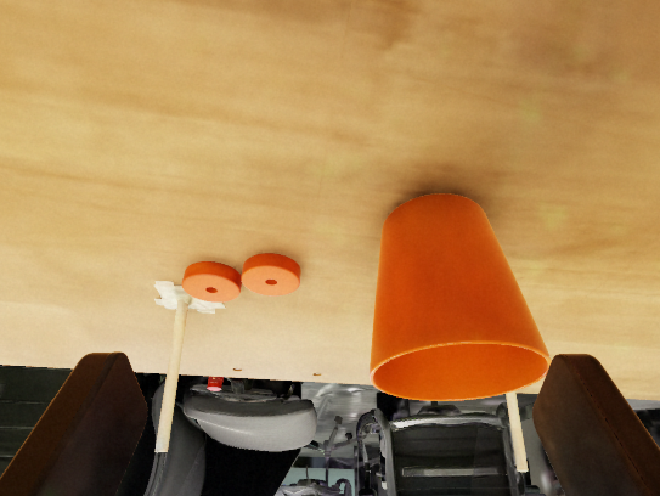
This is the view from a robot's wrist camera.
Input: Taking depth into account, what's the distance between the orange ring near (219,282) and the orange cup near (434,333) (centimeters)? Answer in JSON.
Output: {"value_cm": 15.3}
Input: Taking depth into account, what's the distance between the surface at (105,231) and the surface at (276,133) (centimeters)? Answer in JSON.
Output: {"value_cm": 12.7}
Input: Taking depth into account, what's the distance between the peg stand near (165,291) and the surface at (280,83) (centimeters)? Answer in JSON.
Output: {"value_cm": 18.4}
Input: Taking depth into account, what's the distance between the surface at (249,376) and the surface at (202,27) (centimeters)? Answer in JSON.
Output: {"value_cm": 36.6}
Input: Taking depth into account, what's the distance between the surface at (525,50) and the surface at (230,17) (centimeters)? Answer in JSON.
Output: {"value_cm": 10.5}
